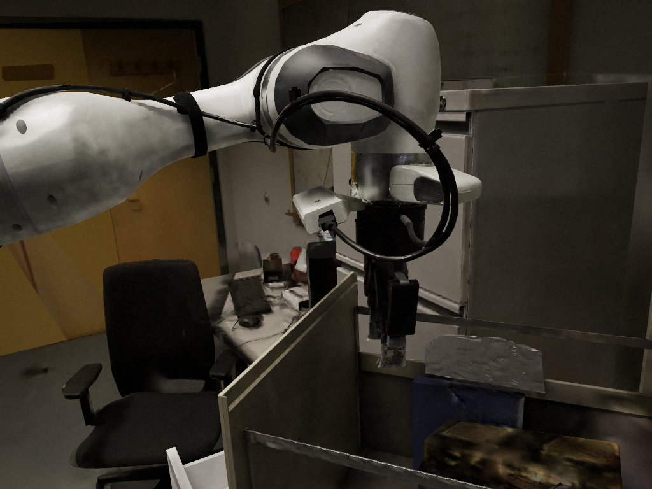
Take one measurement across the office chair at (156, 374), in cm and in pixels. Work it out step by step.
Physical size ≈ 57.9 cm
Endpoints: (74, 374), (231, 374)
Size in the image = 231 - 74 = 157 px
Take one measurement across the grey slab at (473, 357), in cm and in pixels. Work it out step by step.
Physical size ≈ 15.3 cm
Endpoints: (424, 349), (542, 369)
Size in the image = √((542 - 424)² + (369 - 349)²) = 120 px
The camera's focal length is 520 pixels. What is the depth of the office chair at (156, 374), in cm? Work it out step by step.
Distance from the camera = focal length × physical size / size in the image = 520 × 57.9 / 157 = 191.8 cm
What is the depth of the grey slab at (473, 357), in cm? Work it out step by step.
Distance from the camera = focal length × physical size / size in the image = 520 × 15.3 / 120 = 66.3 cm
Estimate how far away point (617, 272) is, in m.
1.054
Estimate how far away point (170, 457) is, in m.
1.085
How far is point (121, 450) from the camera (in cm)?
175.6
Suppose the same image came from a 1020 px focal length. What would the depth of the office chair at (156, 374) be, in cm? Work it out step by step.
Distance from the camera = focal length × physical size / size in the image = 1020 × 57.9 / 157 = 376.2 cm
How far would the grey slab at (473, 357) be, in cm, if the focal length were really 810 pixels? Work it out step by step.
Distance from the camera = focal length × physical size / size in the image = 810 × 15.3 / 120 = 103.3 cm
